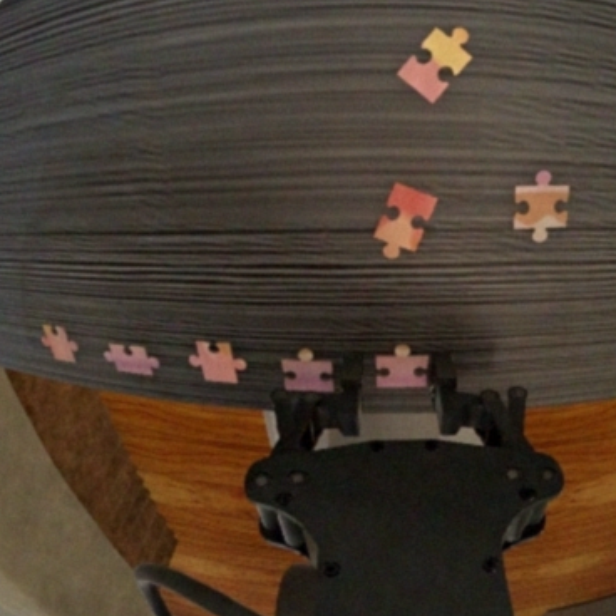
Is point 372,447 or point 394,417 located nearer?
point 372,447

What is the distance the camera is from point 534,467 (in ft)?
0.345

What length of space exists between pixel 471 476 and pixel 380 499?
2.6cm

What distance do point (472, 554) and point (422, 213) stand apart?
10.7 centimetres

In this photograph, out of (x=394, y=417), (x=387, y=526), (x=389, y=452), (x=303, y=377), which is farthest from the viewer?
(x=394, y=417)

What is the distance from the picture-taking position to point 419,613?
7.5 centimetres

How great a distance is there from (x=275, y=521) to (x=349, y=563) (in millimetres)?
36

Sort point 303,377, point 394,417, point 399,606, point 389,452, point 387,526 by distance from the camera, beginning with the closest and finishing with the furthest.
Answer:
point 399,606, point 387,526, point 389,452, point 303,377, point 394,417

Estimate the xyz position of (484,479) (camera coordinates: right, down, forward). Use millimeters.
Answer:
(47, 50, 106)

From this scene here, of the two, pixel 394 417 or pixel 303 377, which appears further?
pixel 394 417

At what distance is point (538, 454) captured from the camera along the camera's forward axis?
0.109m

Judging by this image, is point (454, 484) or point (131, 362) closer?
point (454, 484)

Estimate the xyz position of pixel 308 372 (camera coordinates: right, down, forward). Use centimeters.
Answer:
(0.0, 2.7, 17.9)

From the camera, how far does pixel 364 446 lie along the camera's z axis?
0.407 ft

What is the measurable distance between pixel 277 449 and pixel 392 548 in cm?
5.0

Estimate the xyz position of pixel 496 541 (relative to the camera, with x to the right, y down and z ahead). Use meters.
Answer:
(0.043, 0.060, 0.088)

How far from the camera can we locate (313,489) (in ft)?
0.365

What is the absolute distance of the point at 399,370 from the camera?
0.171m

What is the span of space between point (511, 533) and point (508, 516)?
18mm

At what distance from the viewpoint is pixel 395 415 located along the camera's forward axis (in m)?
0.574

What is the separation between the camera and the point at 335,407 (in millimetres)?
152

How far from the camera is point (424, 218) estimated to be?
0.139 m

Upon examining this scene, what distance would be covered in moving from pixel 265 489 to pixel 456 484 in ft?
0.170
